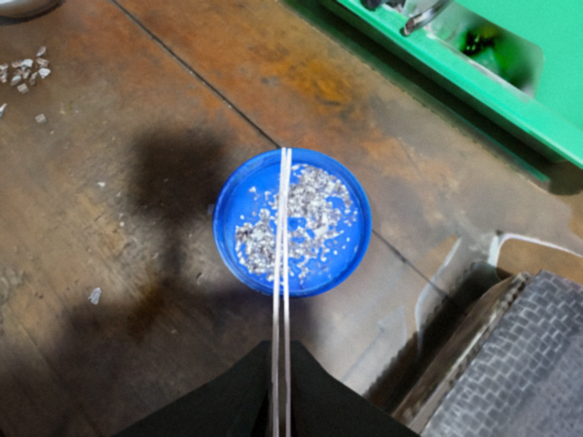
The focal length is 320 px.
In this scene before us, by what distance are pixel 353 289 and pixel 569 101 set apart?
184mm

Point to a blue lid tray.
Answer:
(313,282)

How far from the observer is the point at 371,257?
17.4 centimetres

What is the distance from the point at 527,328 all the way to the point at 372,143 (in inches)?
4.78

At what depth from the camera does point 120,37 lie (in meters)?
0.224

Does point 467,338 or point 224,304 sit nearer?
point 467,338

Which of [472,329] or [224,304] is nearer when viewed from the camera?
[472,329]

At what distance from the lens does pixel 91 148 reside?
0.196 m

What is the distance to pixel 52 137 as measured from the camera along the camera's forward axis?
198 mm

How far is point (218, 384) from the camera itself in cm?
6.1

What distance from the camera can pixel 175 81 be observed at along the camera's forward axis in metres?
0.212

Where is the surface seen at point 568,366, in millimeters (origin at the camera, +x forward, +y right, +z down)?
(118, 102, 54)

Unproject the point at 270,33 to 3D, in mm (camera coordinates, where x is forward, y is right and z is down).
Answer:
(225, -15, -129)

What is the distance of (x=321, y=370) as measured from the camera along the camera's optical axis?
7.0 cm

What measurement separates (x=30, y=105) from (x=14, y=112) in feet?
0.034

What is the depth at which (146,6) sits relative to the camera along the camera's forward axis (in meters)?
0.233

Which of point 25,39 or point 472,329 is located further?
point 25,39

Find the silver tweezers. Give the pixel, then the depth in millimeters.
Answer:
[274,410], 92 millimeters

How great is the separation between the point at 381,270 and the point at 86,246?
16.0 cm
